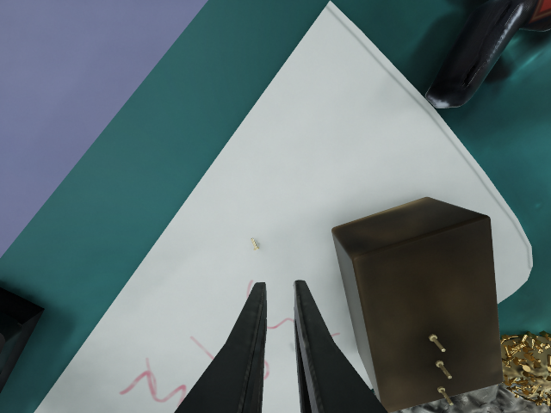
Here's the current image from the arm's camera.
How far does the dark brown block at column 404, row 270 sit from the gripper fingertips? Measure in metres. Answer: 0.070 meters
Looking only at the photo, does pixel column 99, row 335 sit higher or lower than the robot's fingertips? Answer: lower
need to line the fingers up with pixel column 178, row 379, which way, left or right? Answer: left
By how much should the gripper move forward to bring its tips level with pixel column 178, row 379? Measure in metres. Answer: 0.016 meters
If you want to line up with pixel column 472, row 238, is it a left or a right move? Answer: right
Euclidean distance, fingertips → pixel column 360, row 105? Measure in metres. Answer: 0.121 meters
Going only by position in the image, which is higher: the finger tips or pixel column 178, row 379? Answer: the finger tips
